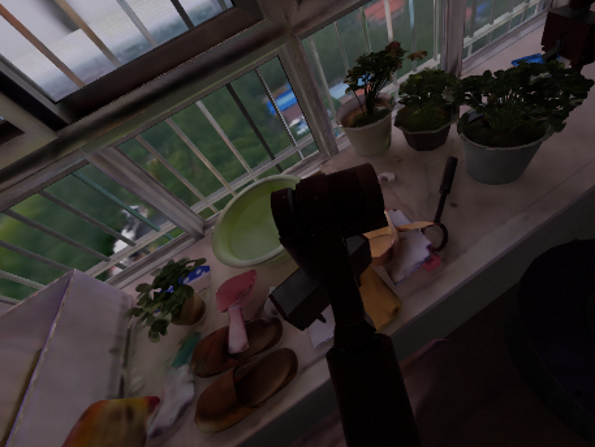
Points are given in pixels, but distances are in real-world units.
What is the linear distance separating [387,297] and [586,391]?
0.553 metres

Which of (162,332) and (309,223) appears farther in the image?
(162,332)

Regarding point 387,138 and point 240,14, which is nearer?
point 240,14

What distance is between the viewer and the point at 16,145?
2.241 ft

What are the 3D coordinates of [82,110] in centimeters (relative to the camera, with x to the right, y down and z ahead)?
(-55.6, -32.1, 72.0)

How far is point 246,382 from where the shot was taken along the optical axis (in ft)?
2.124

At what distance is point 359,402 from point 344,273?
3.65 inches

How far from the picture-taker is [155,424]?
68.8cm

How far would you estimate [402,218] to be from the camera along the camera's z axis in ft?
2.142

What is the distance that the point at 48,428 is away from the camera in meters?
0.622

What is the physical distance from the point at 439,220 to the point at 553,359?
478 mm

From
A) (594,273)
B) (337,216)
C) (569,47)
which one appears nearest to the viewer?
(337,216)

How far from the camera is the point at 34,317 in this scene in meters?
0.931

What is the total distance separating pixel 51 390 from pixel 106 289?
32.1cm

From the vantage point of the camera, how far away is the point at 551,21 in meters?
0.496

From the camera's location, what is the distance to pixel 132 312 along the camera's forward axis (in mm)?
754

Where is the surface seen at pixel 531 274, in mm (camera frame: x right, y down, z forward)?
(785, 159, 702)
